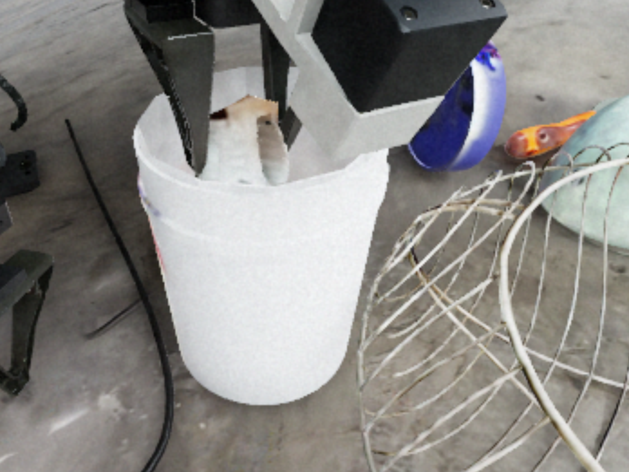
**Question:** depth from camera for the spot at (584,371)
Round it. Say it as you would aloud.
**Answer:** thirteen inches

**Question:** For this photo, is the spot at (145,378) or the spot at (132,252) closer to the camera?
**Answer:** the spot at (145,378)

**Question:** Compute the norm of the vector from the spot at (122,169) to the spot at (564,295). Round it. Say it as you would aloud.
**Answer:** sixteen inches

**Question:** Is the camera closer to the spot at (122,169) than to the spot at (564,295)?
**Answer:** no

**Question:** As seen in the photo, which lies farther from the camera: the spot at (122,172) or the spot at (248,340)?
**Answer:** the spot at (122,172)

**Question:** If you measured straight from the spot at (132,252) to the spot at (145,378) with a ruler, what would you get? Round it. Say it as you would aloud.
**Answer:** five inches

